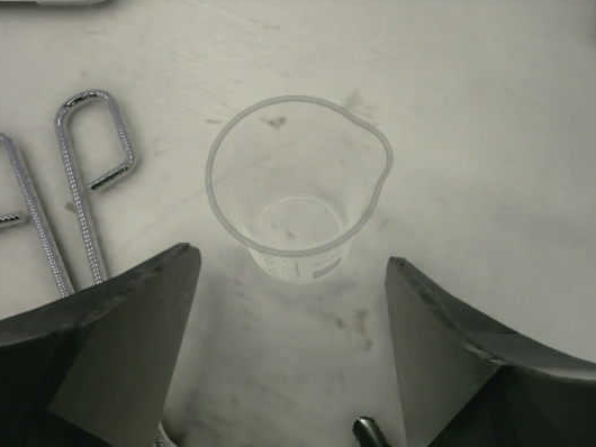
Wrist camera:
- Are the gripper fingertips closer than 0.03 m to the clear beaker at x=289, y=190?
= no
- Identify the one nearer the gripper fingertips: the spot at pixel x=143, y=15 or the spot at pixel x=536, y=158.
= spot at pixel x=536, y=158
- If the gripper were to line up with the spot at pixel x=164, y=42, would it shift left or right?
= left
- Question for the scene: gripper goes 0.27 m ahead in its facing direction — is the spot at pixel x=164, y=42 still beyond it?
= no
